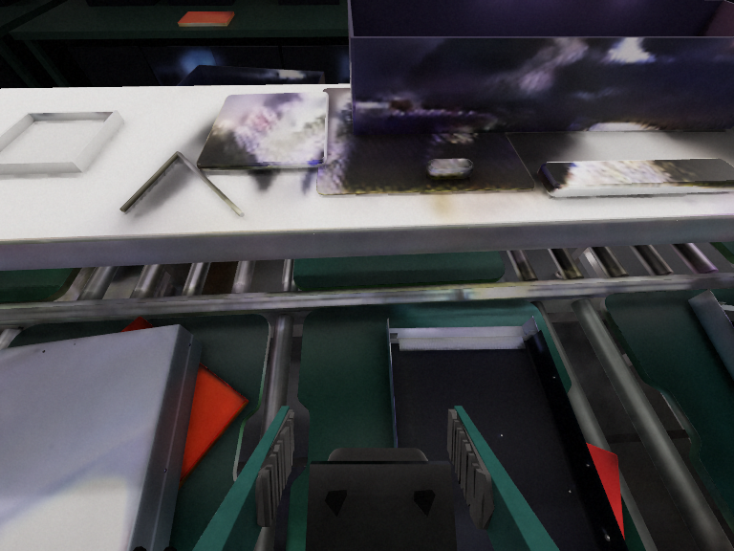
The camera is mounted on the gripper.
Distance of the thin dark mat at x=382, y=157 from camera < 24 cm? Return a boolean.
false
the steel roller at x=657, y=442 further than 20 cm from cam
Return a boolean.
true
Out of the spot at pixel x=293, y=373 and the shallow tray at x=48, y=134, which is closer in?
shallow tray at x=48, y=134
Looking at this photo, what's the depth of the spot at pixel x=352, y=167, in cm?
29.0
From where this photo was taken, how far away is the spot at pixel x=280, y=453, in cm?
12.3
Distance of the shallow tray at x=48, y=134 relative to the spot at pixel x=352, y=167, in cm?
34.4
In the actual world, the thin dark mat at x=382, y=157 is how far from the spot at pixel x=49, y=151, in cm?
35.0
